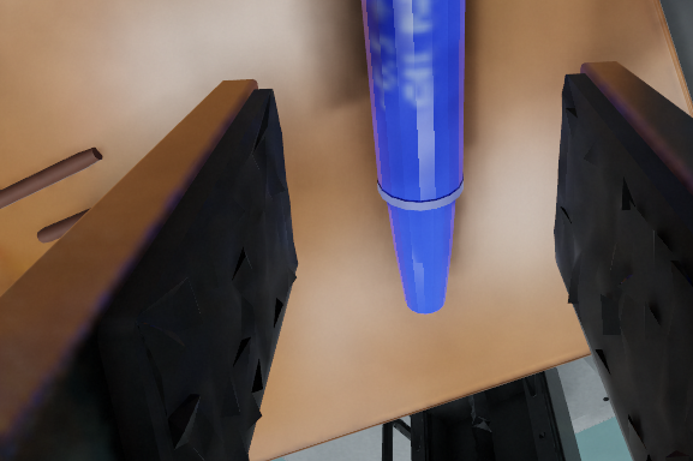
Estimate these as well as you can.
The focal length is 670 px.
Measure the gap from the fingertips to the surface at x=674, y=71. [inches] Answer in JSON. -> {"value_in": 2}
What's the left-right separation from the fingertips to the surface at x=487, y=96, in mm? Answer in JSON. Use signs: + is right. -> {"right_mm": 10}
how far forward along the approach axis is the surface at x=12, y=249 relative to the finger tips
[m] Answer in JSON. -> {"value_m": 0.03}
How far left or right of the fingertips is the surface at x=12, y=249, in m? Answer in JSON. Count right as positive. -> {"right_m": -0.07}
